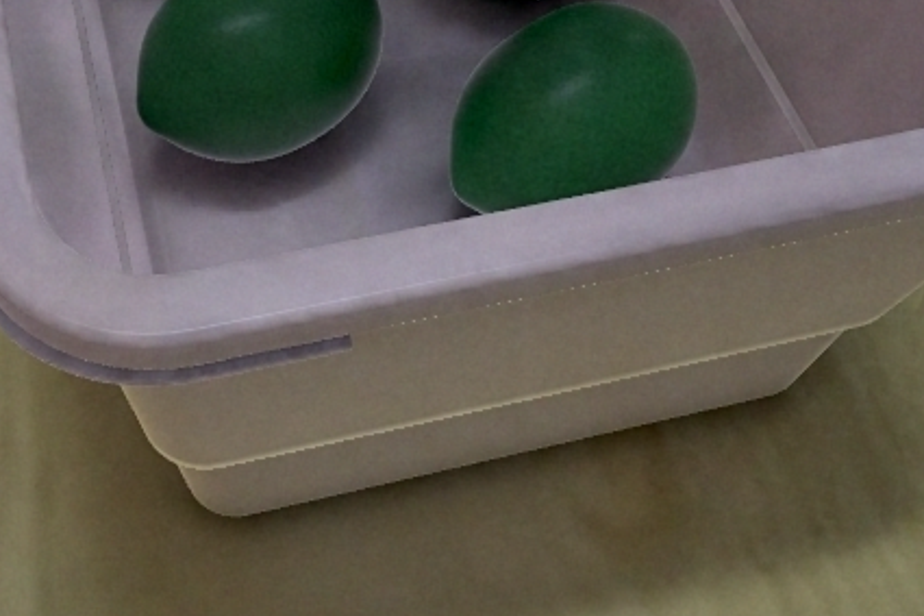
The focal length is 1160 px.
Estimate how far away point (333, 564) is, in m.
0.28
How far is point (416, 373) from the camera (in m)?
0.22
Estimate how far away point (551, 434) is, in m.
0.28
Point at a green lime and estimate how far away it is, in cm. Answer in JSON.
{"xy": [285, 3], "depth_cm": 29.7}
